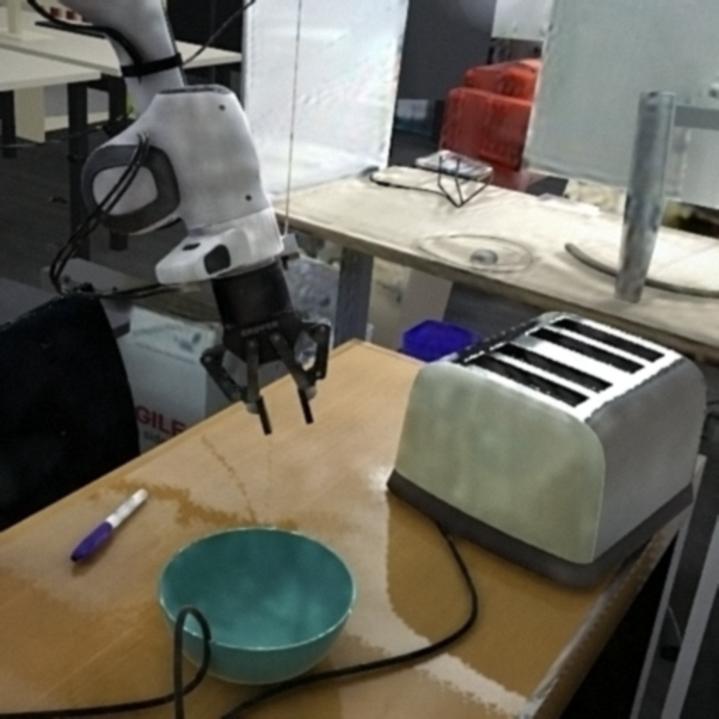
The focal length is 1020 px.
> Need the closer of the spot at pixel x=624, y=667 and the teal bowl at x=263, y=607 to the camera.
The teal bowl at x=263, y=607
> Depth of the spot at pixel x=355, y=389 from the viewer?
140.9cm
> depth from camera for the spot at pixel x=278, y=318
104.1cm
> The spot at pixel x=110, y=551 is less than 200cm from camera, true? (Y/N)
Y
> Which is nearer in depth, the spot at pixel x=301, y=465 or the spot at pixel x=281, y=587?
The spot at pixel x=281, y=587
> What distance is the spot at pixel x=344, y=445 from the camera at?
126.4cm
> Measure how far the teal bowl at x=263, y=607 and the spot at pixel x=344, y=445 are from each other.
33.9cm
